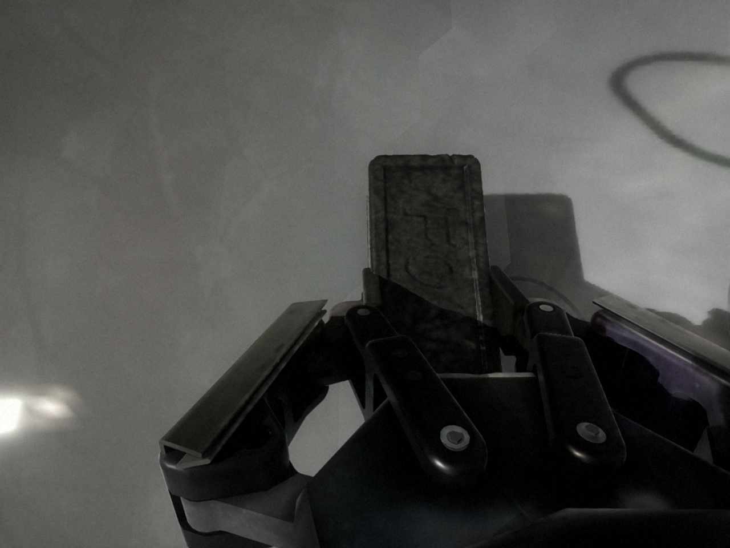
Estimate, in the real 3D scene, the distance from the spot at column 443, row 503 to the spot at column 501, row 488. (in cm) Answer: Around 1.1 cm, point to point.
In terms of distance from the camera, does the spot at column 287, row 458 exceed the spot at column 479, row 225? Yes or no? Answer: no
Can you tell how far the spot at column 440, row 160 is from the camera? (in cm) Answer: Estimated at 17.0 cm.
Is the gap between the camera and the spot at column 443, row 503 smaller than 5 cm? Yes or no? Answer: no
I'd like to know how much farther the spot at column 428, row 244 is than the spot at column 544, row 504 from where the camera is. (in cm) Answer: About 9.6 cm further away.
does the spot at column 501, row 488 exceed 5 cm in distance from the camera
Yes or no? Answer: yes
